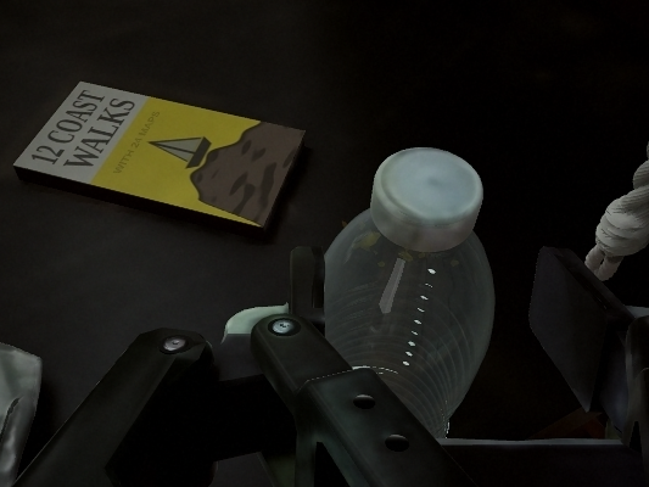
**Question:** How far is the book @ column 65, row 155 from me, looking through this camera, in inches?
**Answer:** It's about 17.6 inches away.

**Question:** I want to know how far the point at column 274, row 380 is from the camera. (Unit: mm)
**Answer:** Close to 109 millimetres.

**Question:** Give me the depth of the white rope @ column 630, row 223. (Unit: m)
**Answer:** It's 0.232 metres away.

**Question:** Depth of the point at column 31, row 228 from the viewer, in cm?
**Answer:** The camera is 42.5 centimetres from the point at column 31, row 228.

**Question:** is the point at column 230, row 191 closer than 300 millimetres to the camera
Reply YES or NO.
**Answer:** NO

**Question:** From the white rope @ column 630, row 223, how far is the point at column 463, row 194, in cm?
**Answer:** Best guess: 8.4 centimetres.

